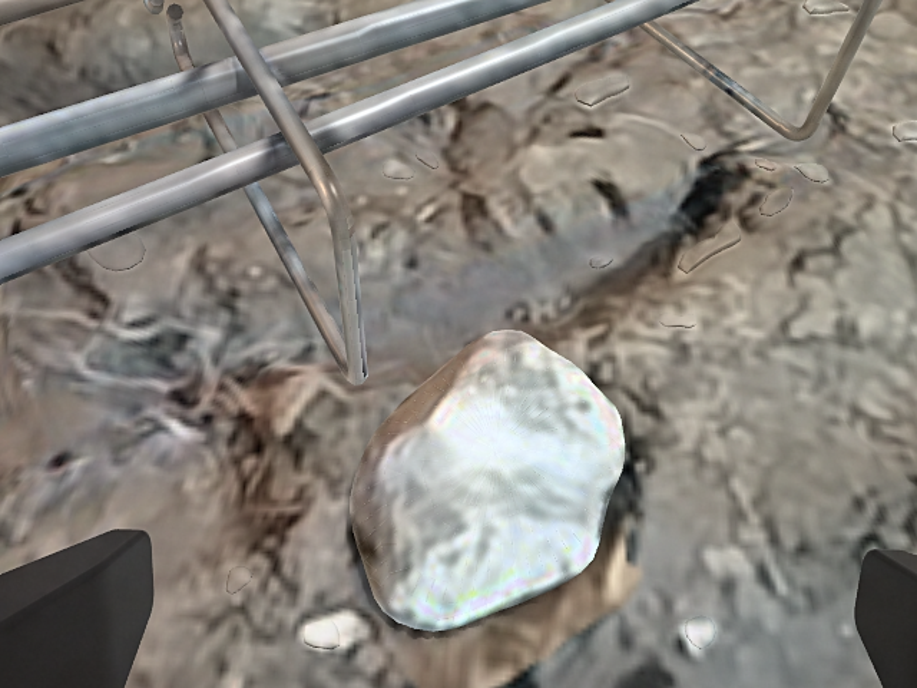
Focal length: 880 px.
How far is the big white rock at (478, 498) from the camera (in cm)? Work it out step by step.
True size: about 13.9 cm
Opposite edges: (374, 598), (596, 387)
Apparent size = sqrt((596 - 374)^2 + (598 - 387)^2) = 306 px
Depth = focal length * true size / apparent size = 880 * 13.9 / 306 = 40.0 cm
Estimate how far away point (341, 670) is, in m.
0.344
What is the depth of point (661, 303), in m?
0.454
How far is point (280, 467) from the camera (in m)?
0.395
